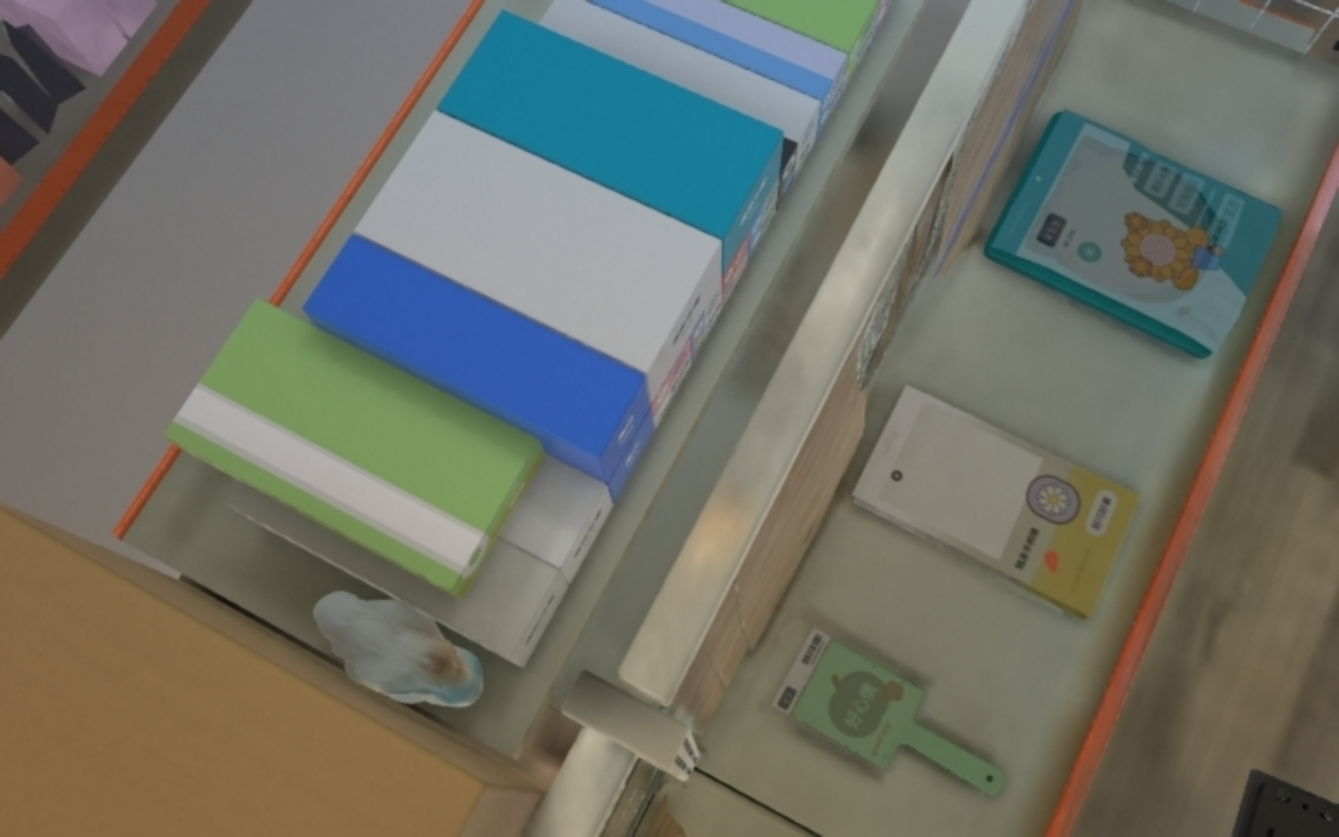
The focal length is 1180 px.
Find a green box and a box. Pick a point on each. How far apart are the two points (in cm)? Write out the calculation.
Green box: at (433, 501), depth ~ 64.4 cm
Box: at (515, 72), depth ~ 70.2 cm
Difference across the image ~ 25.3 cm
Depth difference = 70.2 - 64.4 = 5.8 cm
Total distance = sqrt(difference across the image**2 + depth difference**2) = sqrt(25.3**2 + 5.8**2) = 26.0 cm
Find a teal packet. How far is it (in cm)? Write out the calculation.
Pixel: (1189, 267)
Opposite edges: (1019, 179), (1249, 289)
Size in the image = sqrt((1249 - 1019)**2 + (289 - 179)**2) = 255 px
Actual size ~ 23.5 cm
Distance from the camera = focal length * actual size / size in the image = 1180 * 23.5 / 255 = 108.7 cm
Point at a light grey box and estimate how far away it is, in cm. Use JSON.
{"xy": [546, 511], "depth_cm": 66.8}
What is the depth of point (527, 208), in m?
0.673
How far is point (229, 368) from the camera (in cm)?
67.3
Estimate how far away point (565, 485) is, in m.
0.673
